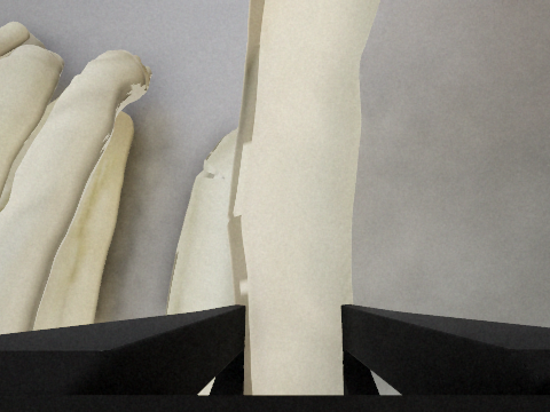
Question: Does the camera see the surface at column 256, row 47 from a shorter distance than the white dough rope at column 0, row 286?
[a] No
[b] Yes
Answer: b

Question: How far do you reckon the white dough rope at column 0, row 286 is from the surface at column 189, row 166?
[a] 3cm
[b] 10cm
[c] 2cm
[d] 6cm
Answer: b

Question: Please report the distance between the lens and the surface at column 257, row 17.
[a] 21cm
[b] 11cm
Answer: b

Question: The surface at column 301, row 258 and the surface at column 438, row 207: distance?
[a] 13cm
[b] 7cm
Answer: a

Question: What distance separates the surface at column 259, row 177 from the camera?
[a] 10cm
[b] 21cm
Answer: a

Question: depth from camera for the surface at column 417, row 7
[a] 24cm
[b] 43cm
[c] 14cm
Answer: a

